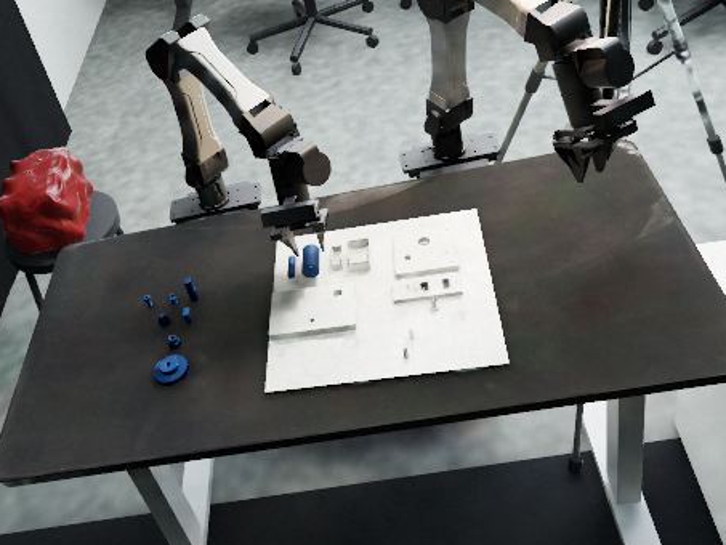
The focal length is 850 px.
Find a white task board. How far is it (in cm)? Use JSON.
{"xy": [420, 292], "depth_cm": 143.7}
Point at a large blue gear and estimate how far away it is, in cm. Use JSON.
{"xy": [170, 375], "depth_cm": 143.2}
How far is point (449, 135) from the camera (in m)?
1.680
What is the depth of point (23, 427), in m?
1.437
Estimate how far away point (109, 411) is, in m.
1.418
